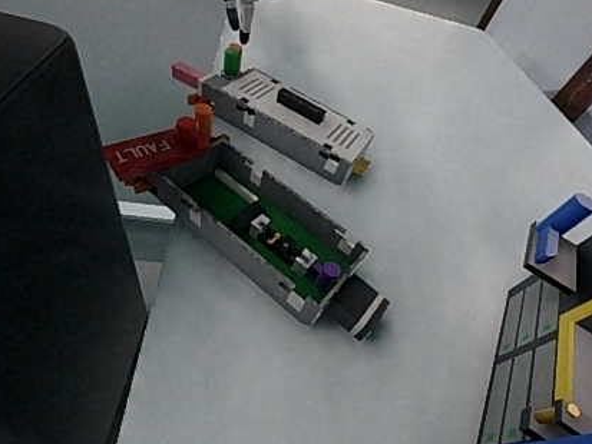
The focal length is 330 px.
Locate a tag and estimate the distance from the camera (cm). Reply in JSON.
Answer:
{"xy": [139, 151], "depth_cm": 24.8}

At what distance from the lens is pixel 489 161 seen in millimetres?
426

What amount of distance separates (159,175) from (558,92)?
2.823 ft

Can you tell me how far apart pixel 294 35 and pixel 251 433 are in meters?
0.54

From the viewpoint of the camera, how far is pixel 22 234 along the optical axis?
364mm

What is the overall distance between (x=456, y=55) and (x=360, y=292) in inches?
24.70

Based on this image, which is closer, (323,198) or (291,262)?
(291,262)

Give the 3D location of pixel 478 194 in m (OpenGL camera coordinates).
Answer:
(0.212, 0.034, -0.376)

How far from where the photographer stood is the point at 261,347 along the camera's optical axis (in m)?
0.22

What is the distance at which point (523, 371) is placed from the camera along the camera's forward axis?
0.21m

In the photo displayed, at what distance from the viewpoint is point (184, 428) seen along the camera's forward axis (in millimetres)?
185

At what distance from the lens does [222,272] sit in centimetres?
24.6

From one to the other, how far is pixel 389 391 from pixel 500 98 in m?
0.56

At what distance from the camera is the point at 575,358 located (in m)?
0.18

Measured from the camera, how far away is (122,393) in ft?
2.83

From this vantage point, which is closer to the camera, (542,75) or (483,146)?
(483,146)

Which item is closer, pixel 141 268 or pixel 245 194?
pixel 245 194

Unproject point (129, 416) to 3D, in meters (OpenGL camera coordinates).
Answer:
(-0.087, -0.103, -0.183)
